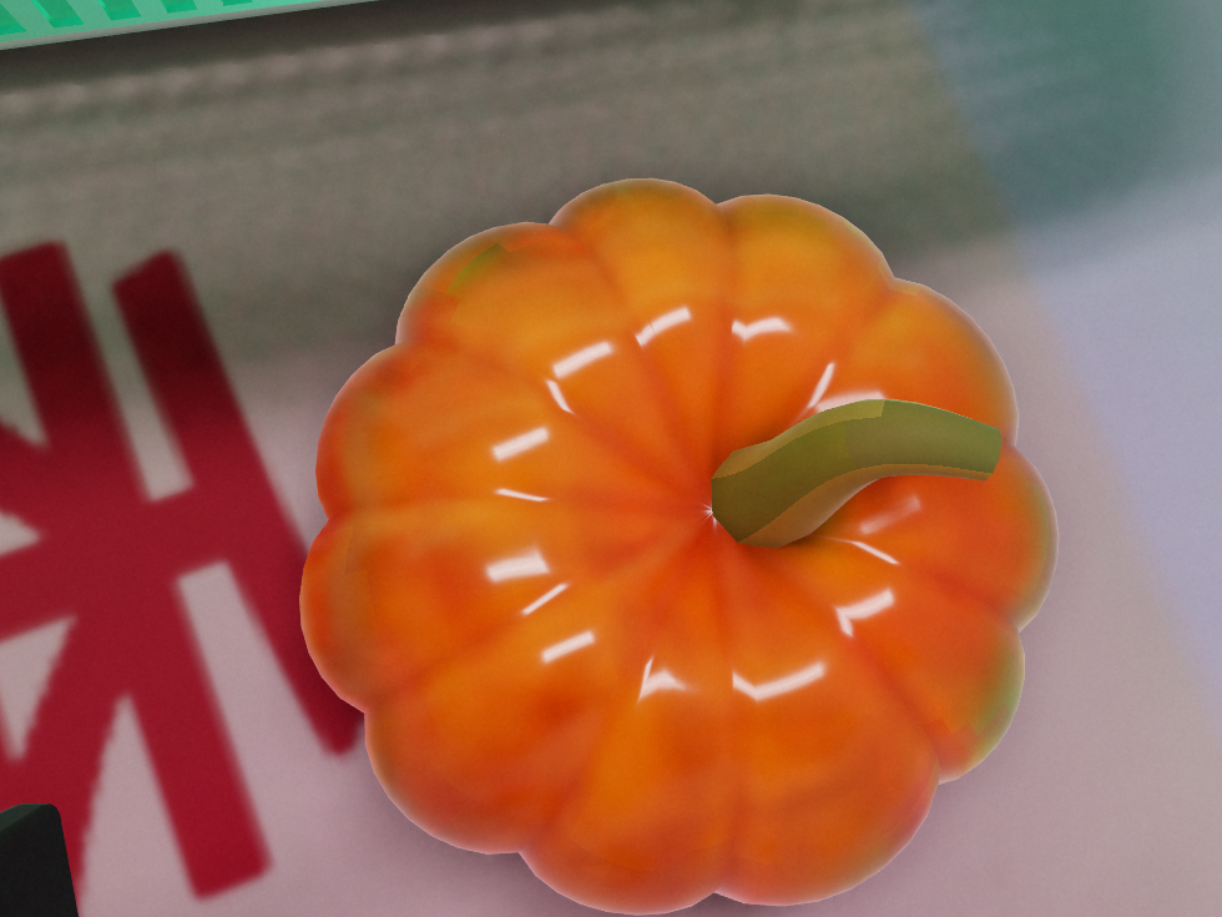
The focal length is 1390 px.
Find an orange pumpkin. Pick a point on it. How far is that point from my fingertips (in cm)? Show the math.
Where the fingertips would meet: at (700, 871), depth ≈ 11.0 cm
Orange pumpkin: at (683, 418), depth ≈ 14.7 cm
Forward = object depth - fingertip depth = 14.7 - 11.0 = 3.7 cm
Right of the fingertips ≈ 0.0 cm
Down from the fingertips ≈ -3.5 cm
Total distance = √(forward² + right² + down²) = √(3.7² + 0.0² + (-3.5)²) = 5.1 cm
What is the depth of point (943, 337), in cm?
15.5
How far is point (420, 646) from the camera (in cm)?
14.0
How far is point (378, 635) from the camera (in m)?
0.142
